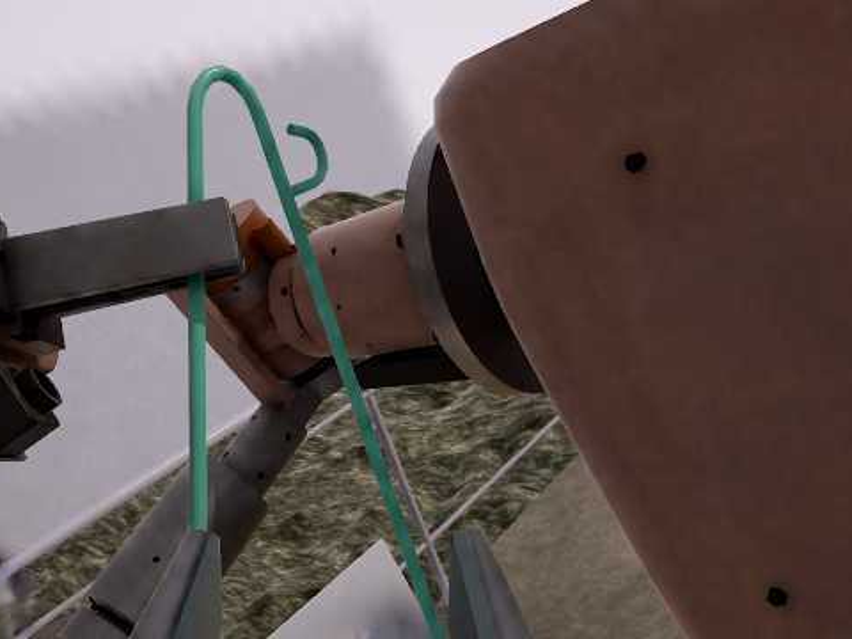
The horizontal and vertical correction to target the point at (774, 586) is 17.2 cm to the right and 8.4 cm down.
Relative to the fingertips, the closer of the point at (767, 565) and the point at (714, 416) is the point at (714, 416).
The point at (774, 586) sits 32.1 cm from the camera.
